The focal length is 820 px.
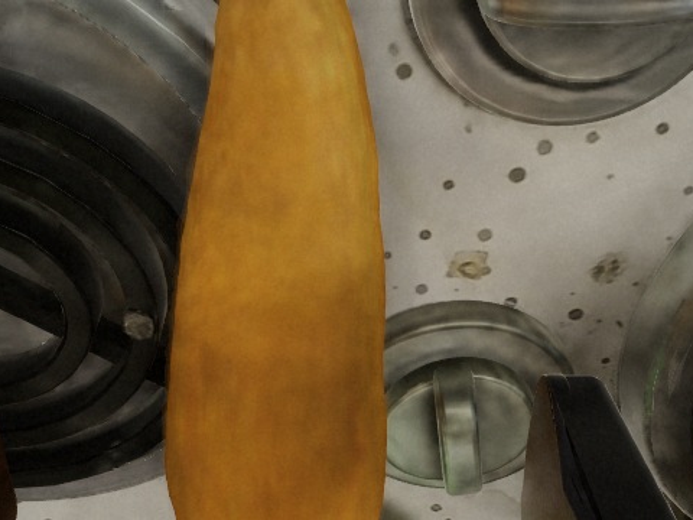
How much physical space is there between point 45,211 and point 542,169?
0.091 meters

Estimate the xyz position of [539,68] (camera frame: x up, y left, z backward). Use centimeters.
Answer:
(3.0, -3.1, -13.1)

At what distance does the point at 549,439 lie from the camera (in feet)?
0.267

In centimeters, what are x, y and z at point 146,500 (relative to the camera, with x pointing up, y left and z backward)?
(-5.9, 4.9, -20.3)

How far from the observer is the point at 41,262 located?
0.141 metres

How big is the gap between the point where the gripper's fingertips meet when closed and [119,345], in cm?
7.1

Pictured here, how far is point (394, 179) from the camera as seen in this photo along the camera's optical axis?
0.154 m

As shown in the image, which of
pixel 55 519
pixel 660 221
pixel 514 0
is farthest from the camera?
pixel 55 519

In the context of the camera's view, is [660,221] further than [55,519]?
No

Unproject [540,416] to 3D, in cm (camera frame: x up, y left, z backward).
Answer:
(-1.6, -2.0, -8.6)

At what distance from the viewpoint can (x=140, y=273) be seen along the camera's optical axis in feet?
0.470

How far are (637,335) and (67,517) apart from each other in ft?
0.471

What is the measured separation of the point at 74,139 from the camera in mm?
128

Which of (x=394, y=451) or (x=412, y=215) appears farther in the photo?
(x=394, y=451)

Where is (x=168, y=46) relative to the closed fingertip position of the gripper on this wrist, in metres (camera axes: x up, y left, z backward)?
(0.051, 0.018, -0.030)

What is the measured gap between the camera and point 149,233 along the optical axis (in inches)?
5.99

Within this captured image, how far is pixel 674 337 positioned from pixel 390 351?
0.056 m

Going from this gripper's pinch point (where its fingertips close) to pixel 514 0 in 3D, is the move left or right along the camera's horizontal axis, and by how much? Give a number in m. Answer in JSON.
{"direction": "right", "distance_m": 0.033}

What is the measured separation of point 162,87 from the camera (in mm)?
136

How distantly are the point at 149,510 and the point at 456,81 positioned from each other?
0.435 ft

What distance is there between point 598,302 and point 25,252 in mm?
112

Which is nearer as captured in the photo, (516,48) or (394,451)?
(516,48)

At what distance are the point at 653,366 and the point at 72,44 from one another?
0.126 meters

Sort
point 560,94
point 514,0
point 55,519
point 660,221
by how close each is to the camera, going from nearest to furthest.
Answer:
point 514,0
point 560,94
point 660,221
point 55,519

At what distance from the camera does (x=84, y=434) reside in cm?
17.6

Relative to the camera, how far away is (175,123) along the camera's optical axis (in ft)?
0.459

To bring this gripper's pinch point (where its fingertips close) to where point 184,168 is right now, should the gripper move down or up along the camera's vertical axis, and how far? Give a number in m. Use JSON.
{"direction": "up", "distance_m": 0.034}
